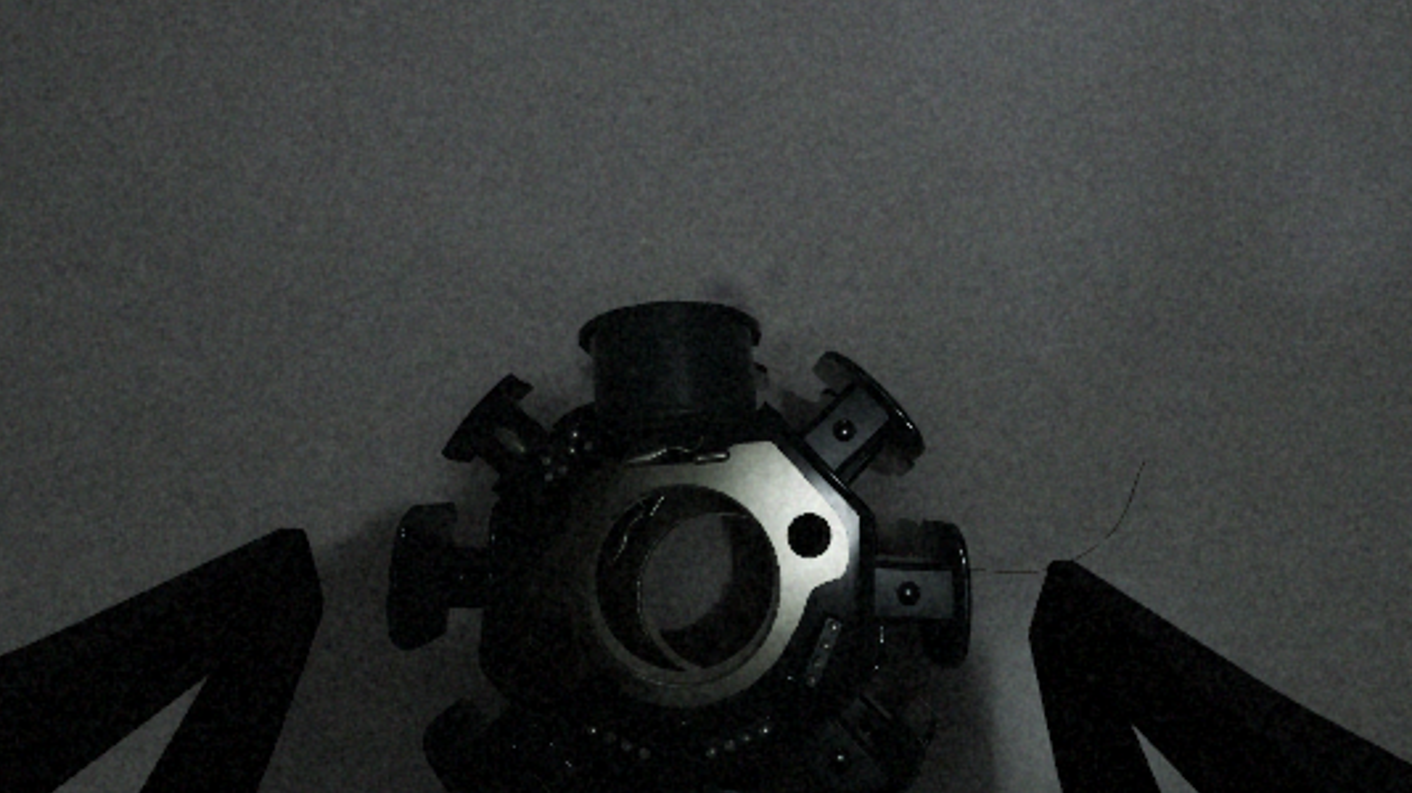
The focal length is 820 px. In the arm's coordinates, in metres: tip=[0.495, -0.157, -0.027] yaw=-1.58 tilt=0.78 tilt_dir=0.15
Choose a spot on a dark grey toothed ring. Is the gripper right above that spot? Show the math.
Dark grey toothed ring: at (649, 384)
Where the gripper would land: (735, 583)
Gap right in the image ≈ -0.007 m
Gap up in the image ≈ 0.027 m
Image right, in the arm's axes = (cos(yaw), sin(yaw)) = (cos(-1.58), sin(-1.58)) = (-0.009, -1.000)
Image up, in the arm's axes = (-sin(yaw), cos(yaw)) = (1.000, -0.009)
Move = gap right × image right + gap up × image up = -0.007 × (-0.009, -1.000) + 0.027 × (1.000, -0.009) = (0.027, 0.007) m
Target = tip + move = (0.495, -0.157) + (0.027, 0.007) = (0.522, -0.150) m
Distance to move = √(0.027² + 0.007²) = 0.028 m
Lined up (within 0.02 m)? 0.028 ≥ 0.02, so no
